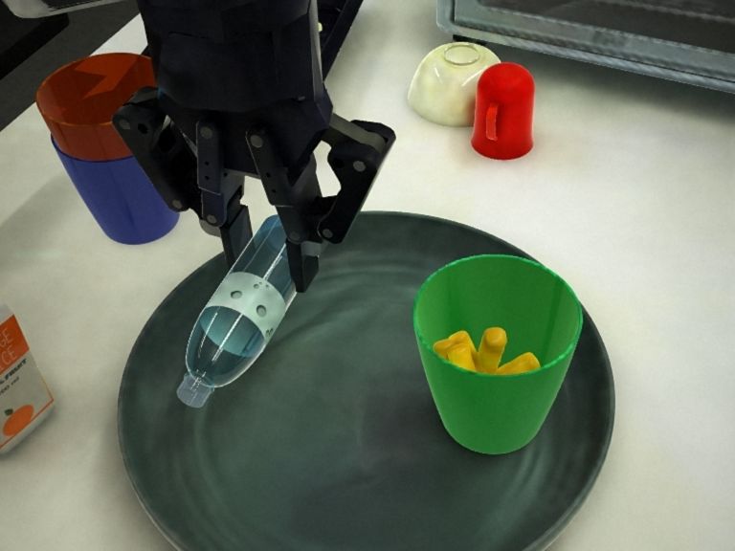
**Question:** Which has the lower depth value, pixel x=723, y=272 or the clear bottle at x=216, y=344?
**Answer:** The clear bottle at x=216, y=344

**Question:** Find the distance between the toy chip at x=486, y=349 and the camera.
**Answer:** 44.1 cm

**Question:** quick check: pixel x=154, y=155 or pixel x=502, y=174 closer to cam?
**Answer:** Pixel x=154, y=155

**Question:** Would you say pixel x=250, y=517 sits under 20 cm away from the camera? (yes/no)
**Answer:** No

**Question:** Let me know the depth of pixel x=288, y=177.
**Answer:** 43.1 cm

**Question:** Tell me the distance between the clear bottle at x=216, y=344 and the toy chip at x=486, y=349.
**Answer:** 13.0 cm

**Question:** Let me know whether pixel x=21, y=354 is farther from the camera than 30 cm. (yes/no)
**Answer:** Yes

